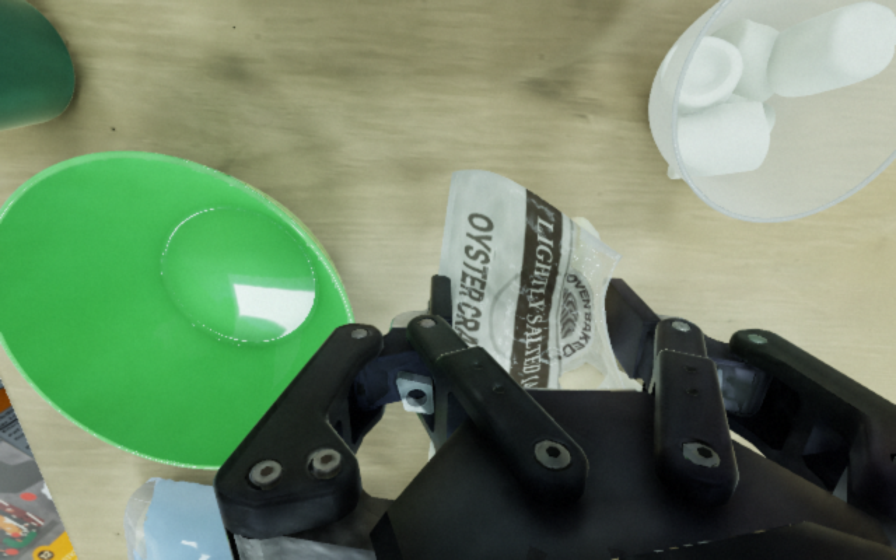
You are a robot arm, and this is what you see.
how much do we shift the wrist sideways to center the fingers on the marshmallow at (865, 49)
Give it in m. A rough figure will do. Right: 0.12 meters.
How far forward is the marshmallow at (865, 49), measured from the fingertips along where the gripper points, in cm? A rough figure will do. 2 centimeters.
